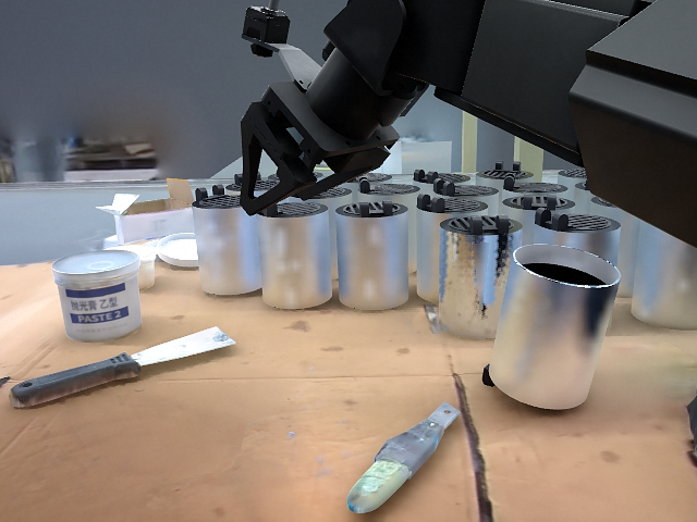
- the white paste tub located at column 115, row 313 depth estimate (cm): 65.5
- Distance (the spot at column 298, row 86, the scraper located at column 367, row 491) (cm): 27.9
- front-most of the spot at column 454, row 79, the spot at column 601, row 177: spot at column 601, row 177
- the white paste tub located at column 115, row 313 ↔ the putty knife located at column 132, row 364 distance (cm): 9.8
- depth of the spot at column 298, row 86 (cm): 44.6
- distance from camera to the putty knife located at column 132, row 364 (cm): 57.6
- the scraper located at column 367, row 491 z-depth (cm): 39.6
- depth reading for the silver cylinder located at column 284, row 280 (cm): 71.4
